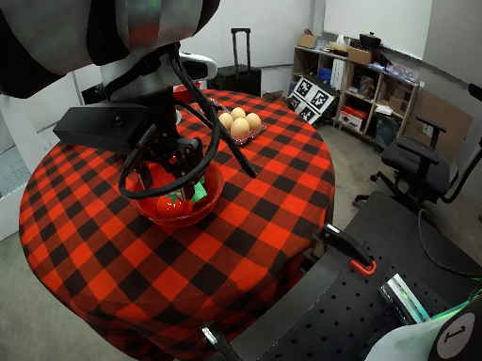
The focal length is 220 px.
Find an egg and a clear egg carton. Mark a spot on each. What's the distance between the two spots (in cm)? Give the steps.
Egg: at (241, 129), depth ≈ 50.0 cm
Clear egg carton: at (235, 140), depth ≈ 52.2 cm
Difference in the image plane ≈ 2.7 cm
Depth difference = 52.2 − 50.0 = 2.2 cm
Total distance = √(difference in the image plane² + depth difference²) = √(2.7² + 2.2²) = 3.5 cm
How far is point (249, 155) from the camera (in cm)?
50.7
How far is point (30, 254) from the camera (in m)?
0.266
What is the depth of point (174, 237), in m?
0.333
